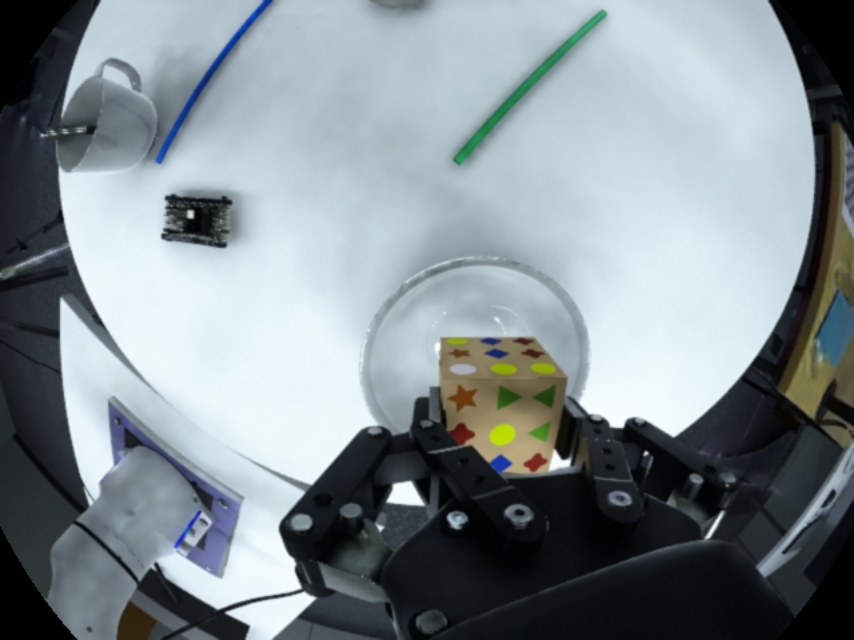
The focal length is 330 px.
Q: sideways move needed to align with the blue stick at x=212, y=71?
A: I'd say 242 millimeters to the left.
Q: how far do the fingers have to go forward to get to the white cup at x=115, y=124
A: Around 27 millimeters forward.
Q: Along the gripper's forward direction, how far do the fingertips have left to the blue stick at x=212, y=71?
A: Approximately 93 millimeters.
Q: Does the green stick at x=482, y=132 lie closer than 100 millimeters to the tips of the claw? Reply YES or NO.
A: NO
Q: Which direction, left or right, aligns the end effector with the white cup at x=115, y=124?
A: Left, as far as I can tell.
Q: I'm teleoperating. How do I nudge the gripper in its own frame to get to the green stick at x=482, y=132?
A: You'd move 10 millimeters to the right, 175 millimeters up and 99 millimeters forward.
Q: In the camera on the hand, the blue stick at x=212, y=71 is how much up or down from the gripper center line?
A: Jog 272 millimeters up.
